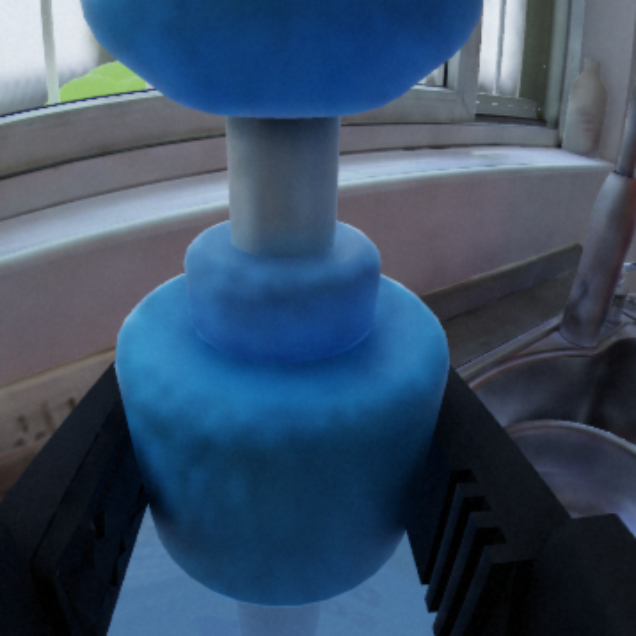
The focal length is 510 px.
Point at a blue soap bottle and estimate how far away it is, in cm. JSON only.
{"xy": [262, 571], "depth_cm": 4.9}
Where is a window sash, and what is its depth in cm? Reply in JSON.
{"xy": [132, 125], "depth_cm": 40.9}
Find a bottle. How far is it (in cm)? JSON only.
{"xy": [587, 89], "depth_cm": 65.8}
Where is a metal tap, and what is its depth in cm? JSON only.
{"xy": [608, 254], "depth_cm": 47.5}
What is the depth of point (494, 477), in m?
0.043
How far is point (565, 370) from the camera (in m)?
0.543
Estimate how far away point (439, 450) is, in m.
0.048
